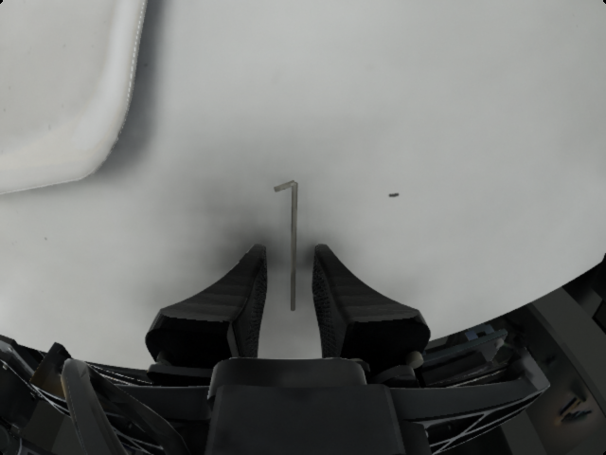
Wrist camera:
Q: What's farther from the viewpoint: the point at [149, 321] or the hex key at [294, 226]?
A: point at [149, 321]
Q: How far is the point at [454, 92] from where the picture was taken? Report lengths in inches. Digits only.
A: 3.8
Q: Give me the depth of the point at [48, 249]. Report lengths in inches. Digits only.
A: 4.7
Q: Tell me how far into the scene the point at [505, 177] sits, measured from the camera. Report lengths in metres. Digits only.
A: 0.116
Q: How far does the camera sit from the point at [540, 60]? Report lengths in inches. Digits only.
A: 3.2
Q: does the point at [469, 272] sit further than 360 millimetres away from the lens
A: No
